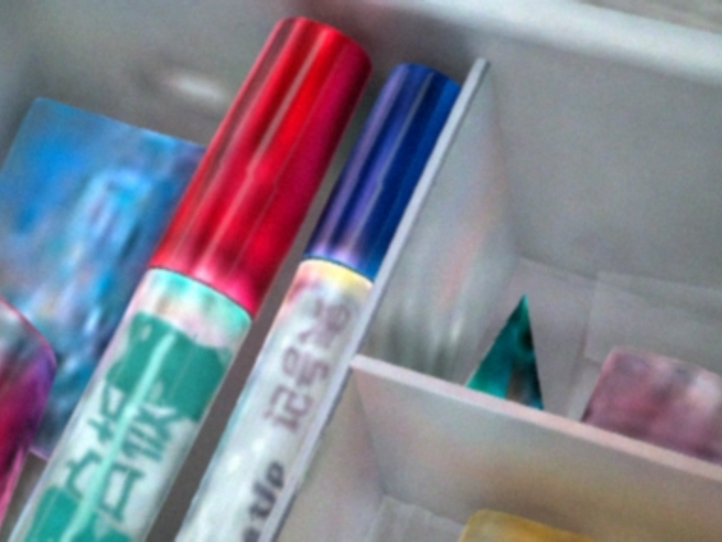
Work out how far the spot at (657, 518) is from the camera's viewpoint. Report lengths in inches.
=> The spot at (657, 518) sits about 11.2 inches away.
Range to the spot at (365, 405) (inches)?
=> 11.7 inches.
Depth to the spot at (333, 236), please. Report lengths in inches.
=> It's roughly 11.8 inches from the lens.
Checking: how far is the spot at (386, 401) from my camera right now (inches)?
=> It's about 11.5 inches away.
